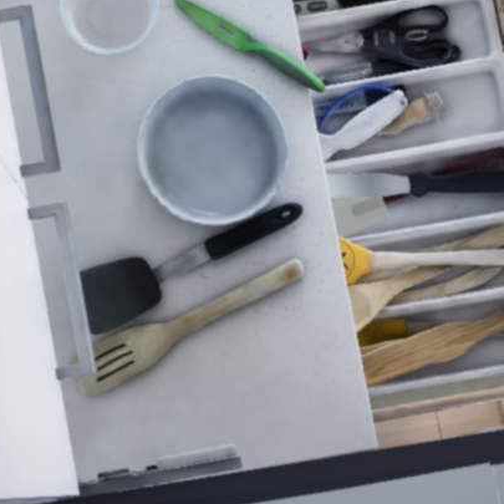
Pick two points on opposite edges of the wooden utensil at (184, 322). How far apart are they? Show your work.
Actual size ≈ 30.0 cm
Edges: (76, 380), (301, 261)
Size in pixels = √((301 − 76)² + (380 − 261)²) = 255 px
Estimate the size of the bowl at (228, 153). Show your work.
Actual size ≈ 17.7 cm
Edges: (212, 74), (212, 225)
Size in pixels = 225 − 74 = 151 px
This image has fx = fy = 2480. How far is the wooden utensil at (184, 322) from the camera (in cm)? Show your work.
Distance from the camera = focal length × actual size ÷ size in pixels = 2480 × 30.0 ÷ 255 = 291.8 cm
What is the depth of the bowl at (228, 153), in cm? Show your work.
Distance from the camera = focal length × actual size ÷ size in pixels = 2480 × 17.7 ÷ 151 = 290.7 cm
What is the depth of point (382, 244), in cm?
309.0
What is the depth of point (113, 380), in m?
2.927
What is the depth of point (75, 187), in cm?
296.6
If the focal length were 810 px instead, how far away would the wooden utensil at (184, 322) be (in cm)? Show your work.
Distance from the camera = focal length × actual size ÷ size in pixels = 810 × 30.0 ÷ 255 = 95.3 cm
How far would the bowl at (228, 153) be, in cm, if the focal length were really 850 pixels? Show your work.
Distance from the camera = focal length × actual size ÷ size in pixels = 850 × 17.7 ÷ 151 = 99.6 cm
